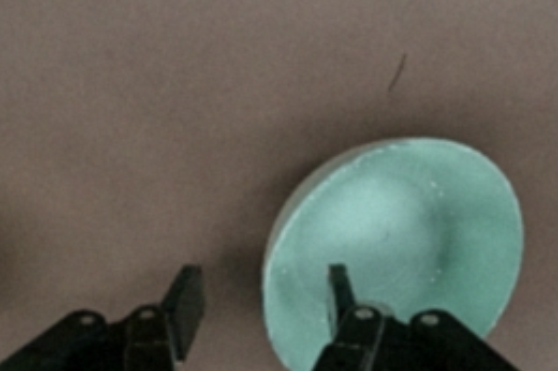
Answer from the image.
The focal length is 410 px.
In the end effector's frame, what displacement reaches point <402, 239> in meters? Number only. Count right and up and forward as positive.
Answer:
[+0.065, +0.005, +0.037]
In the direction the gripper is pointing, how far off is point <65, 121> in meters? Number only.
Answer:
0.011
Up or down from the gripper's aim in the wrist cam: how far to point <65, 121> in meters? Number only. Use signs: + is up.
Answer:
+0.068
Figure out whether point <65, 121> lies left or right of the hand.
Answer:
left
